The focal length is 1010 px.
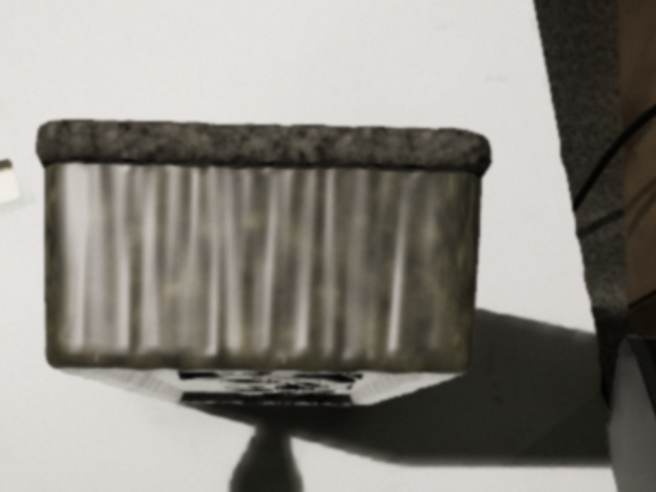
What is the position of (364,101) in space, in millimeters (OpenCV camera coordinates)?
(9, -36, 253)

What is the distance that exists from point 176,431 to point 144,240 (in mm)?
126

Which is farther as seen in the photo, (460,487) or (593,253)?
(593,253)

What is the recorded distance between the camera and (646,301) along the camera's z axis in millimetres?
1139

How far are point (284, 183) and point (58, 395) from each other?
0.136 m

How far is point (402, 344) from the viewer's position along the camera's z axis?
0.113 m

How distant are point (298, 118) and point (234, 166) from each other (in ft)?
0.451

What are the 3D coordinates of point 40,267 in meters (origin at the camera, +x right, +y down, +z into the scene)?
(-0.068, 0.005, 0.239)

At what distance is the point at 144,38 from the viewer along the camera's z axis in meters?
0.254

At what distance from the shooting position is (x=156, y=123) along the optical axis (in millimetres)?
115

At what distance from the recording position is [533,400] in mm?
238

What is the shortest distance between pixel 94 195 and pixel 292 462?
131 mm

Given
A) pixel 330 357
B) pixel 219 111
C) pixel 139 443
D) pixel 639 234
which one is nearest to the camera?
pixel 330 357

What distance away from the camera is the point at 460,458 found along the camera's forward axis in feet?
0.767

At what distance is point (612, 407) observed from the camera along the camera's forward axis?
5.49 inches

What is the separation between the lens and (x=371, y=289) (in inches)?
4.50
